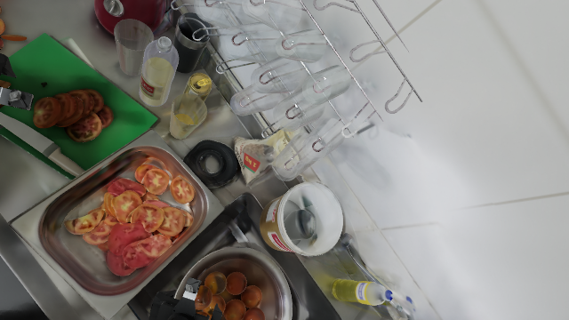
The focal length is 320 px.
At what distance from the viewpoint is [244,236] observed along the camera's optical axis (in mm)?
1113

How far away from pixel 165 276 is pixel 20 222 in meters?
0.468

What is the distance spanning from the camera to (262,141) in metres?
0.903

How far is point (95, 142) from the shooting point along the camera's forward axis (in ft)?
2.521

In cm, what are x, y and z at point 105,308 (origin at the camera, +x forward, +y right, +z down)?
(62.3, -34.9, 28.9)

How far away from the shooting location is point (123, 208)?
2.422 ft

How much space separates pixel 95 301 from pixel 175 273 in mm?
386

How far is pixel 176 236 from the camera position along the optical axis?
0.792m

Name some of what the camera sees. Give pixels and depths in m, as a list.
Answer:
- tomato slice [46,114]: 0.722 m
- yellow dish soap bottle [348,289]: 0.893 m
- black ring lid [201,149]: 0.886 m
- rectangular steel tray [87,194]: 0.735 m
- kitchen knife [52,150]: 0.712 m

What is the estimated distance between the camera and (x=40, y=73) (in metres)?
0.755

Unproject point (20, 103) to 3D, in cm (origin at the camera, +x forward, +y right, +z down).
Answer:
(48.0, -39.7, -8.5)

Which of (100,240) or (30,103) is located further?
(100,240)

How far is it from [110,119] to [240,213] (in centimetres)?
48.1

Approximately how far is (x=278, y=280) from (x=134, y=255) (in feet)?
1.499

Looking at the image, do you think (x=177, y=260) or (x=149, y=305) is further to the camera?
(x=177, y=260)

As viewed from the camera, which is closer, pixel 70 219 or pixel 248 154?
pixel 70 219

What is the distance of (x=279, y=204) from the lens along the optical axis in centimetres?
79.1

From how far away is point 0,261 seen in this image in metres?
1.124
